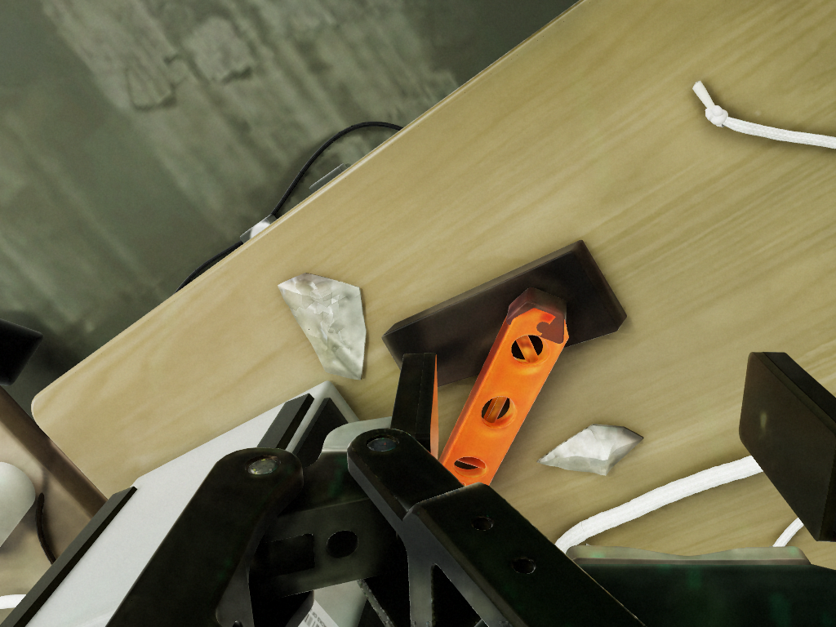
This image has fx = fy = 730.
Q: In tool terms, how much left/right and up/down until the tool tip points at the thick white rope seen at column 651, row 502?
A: right 12.2 cm and down 24.6 cm
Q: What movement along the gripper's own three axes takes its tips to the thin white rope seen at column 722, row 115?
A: right 12.5 cm, up 3.4 cm and forward 28.5 cm
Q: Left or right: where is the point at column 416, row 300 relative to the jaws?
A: left
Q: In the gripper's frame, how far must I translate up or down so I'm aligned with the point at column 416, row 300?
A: down 9.9 cm
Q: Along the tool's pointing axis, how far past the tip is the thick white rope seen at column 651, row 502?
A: 31.3 cm
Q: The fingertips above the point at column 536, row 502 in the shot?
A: yes
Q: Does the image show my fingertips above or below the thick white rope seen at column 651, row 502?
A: above
